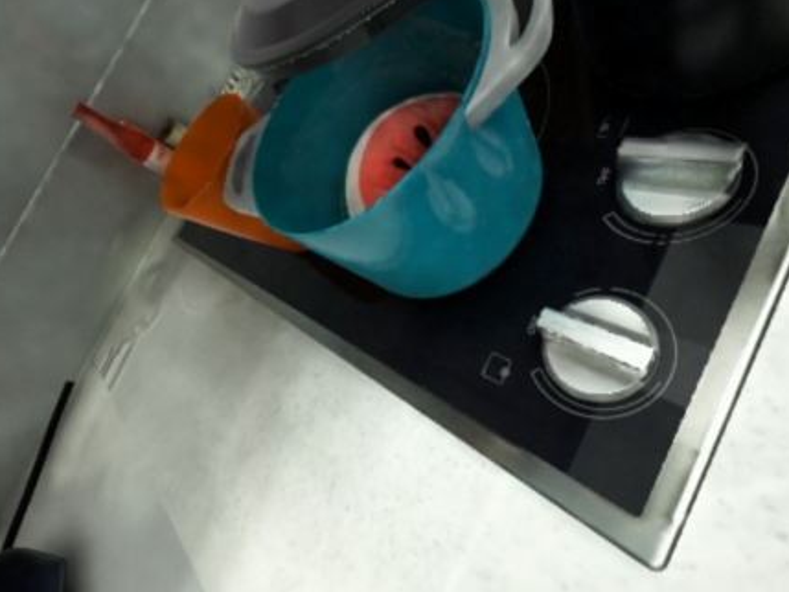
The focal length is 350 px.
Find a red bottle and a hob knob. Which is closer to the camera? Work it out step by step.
Red bottle: pixel (114, 133), depth ≈ 31.7 cm
Hob knob: pixel (613, 357), depth ≈ 11.7 cm
Comparison: 11.7 < 31.7
Answer: hob knob
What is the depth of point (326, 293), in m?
0.231
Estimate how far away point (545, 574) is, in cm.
13.0
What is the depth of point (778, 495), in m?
0.107
